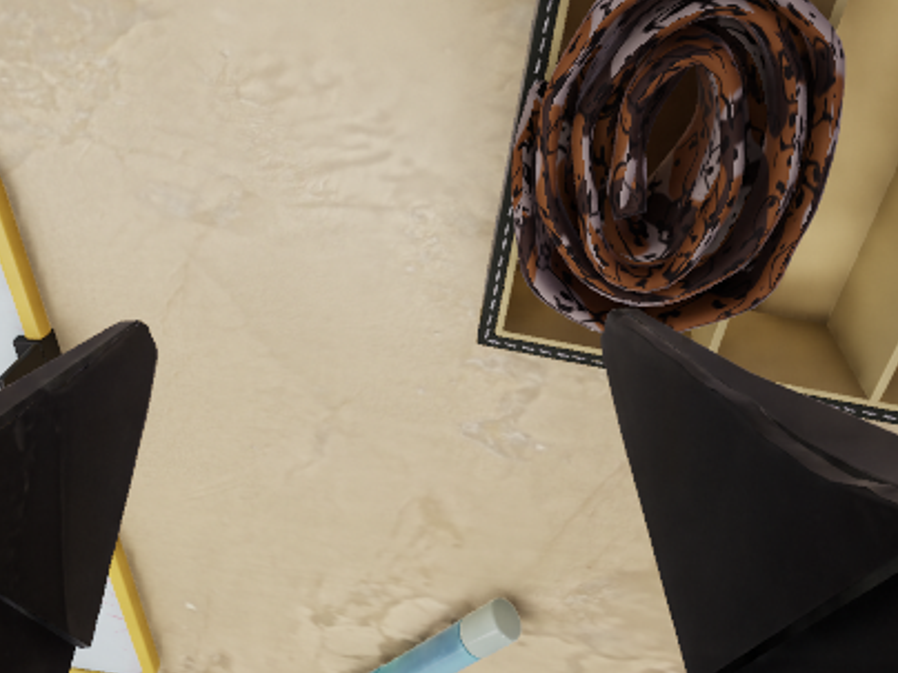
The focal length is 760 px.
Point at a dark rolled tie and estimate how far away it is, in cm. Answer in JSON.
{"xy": [712, 260], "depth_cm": 19.8}
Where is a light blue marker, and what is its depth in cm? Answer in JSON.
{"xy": [472, 643], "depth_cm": 37.4}
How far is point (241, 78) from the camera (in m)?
0.285
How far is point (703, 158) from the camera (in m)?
0.198
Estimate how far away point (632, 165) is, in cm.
18.7
